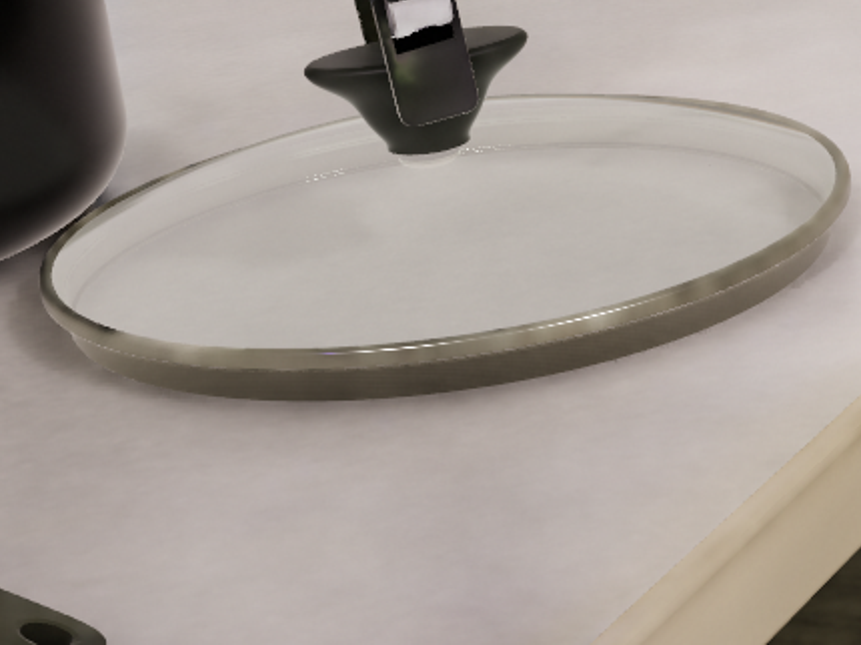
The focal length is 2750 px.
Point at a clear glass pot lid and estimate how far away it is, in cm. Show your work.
Position in the image: (533, 187)
Edges: (38, 276), (840, 150)
Size in pixels = sqrt((840 - 38)**2 + (276 - 150)**2) = 812 px
Real size ~ 23.2 cm
Depth = focal length * real size / size in pixels = 2750 * 23.2 / 812 = 78.6 cm
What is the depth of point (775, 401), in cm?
65.8
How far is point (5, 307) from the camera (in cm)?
82.7
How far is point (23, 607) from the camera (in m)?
0.58
